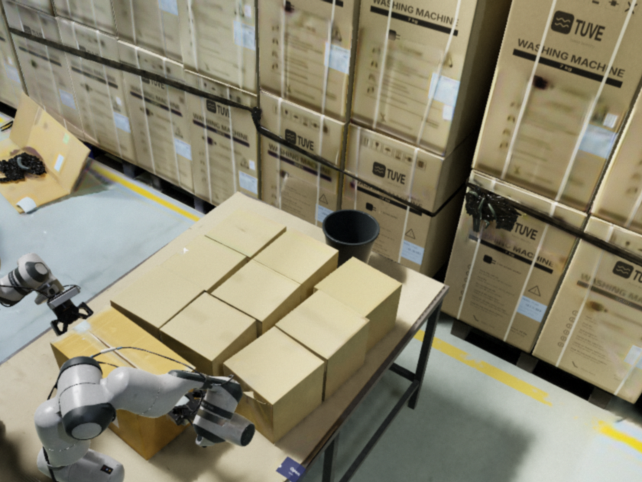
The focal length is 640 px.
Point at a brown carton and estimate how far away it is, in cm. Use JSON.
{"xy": [329, 334], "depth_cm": 236.7}
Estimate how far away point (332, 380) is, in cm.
241.9
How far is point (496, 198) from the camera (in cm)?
314.9
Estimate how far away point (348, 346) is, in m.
2.381
